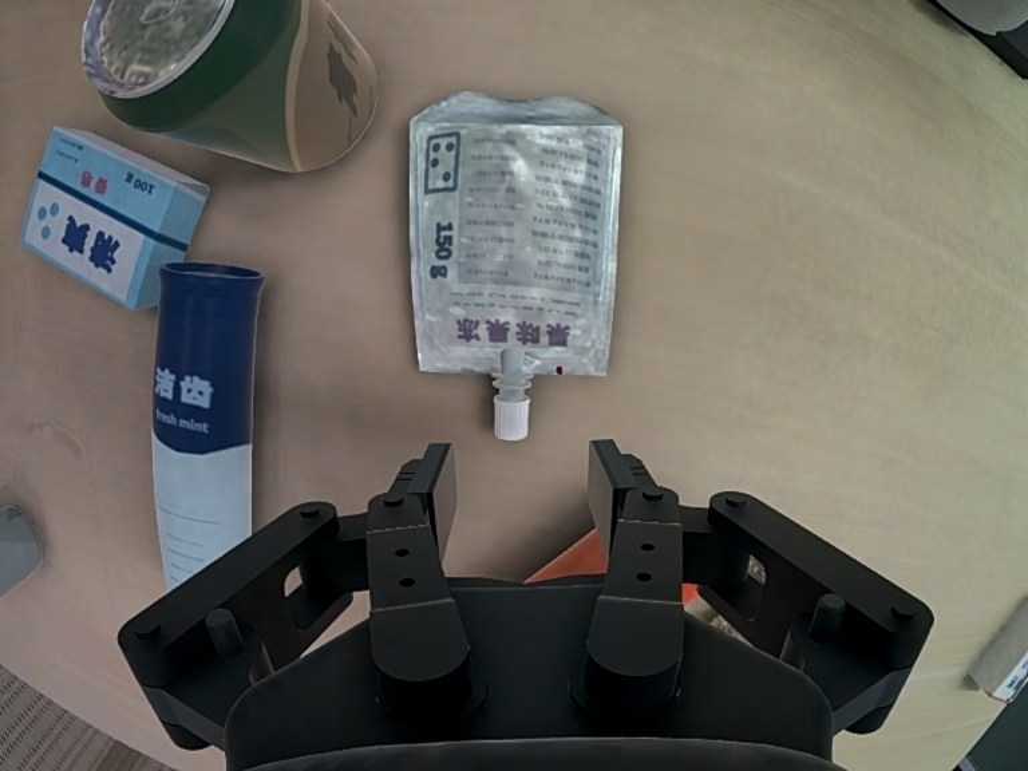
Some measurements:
Prompt: Can you tell whether the silvery drink pouch at (546, 250) is broader than 16 centimetres? Write 1 for yes and 0 for no.
Response: 0

Prompt: So how far is the silvery drink pouch at (546, 250) from the light blue soap box at (153, 221)? Roughly is fine. Reply in plain English.
Response: The distance is about 17 centimetres.

